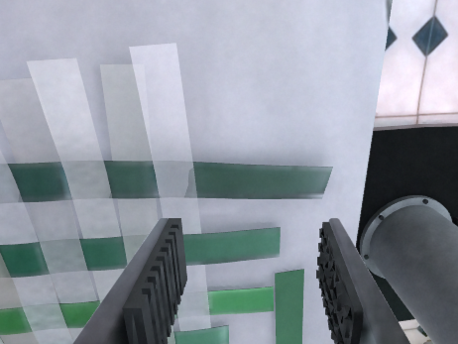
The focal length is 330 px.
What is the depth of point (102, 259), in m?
0.165
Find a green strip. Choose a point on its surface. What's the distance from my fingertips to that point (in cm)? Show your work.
Where the fingertips would meet: at (249, 249), depth ≈ 10.9 cm
Green strip: at (292, 333), depth ≈ 20.7 cm
Ahead = object depth - fingertip depth = 20.7 - 10.9 = 9.8 cm
Right of the fingertips ≈ 2.4 cm
Down from the fingertips ≈ 7.6 cm
Distance = sqrt(ahead^2 + right^2 + down^2) = sqrt(9.8^2 + 2.4^2 + 7.6^2) = 12.6 cm
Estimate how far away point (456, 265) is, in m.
0.523
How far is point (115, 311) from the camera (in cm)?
6.8
